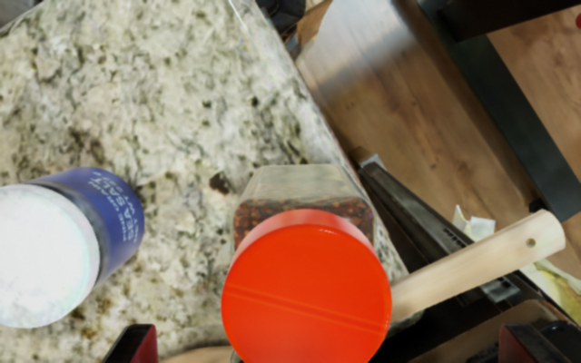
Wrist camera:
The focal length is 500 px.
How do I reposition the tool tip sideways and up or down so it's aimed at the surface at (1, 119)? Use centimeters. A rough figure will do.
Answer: Left by 18 cm and up by 5 cm.
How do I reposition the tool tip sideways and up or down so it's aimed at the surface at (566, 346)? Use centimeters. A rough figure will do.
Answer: Right by 13 cm and down by 6 cm.
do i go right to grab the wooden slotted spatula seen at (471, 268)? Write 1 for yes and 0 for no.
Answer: 1
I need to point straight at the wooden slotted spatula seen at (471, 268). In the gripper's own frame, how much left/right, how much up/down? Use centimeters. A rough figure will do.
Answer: Right by 10 cm and down by 4 cm.
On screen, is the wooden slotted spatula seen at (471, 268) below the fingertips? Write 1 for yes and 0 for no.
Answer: 0.
